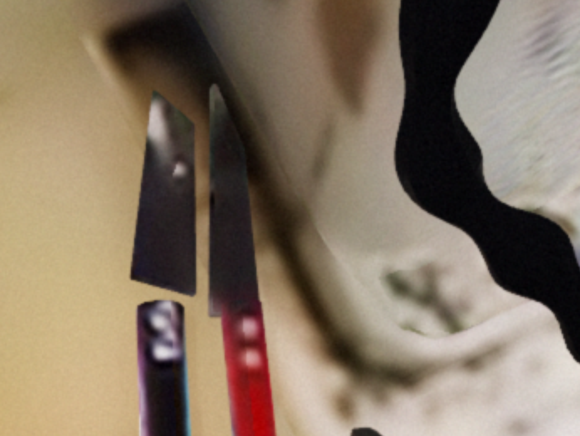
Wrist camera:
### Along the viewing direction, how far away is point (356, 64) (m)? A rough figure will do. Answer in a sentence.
Looking through the camera, point (356, 64) is about 0.12 meters away.

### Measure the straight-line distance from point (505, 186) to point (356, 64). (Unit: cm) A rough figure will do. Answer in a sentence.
As the crow flies, point (505, 186) to point (356, 64) is 4 centimeters.

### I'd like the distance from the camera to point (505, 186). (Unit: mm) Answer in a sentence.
The estimated depth of point (505, 186) from the camera is 145 millimeters.

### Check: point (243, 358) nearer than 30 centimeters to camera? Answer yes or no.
yes

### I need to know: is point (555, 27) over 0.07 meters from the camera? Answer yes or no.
yes

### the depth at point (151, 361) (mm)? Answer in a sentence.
Point (151, 361) sits 131 millimeters from the camera.

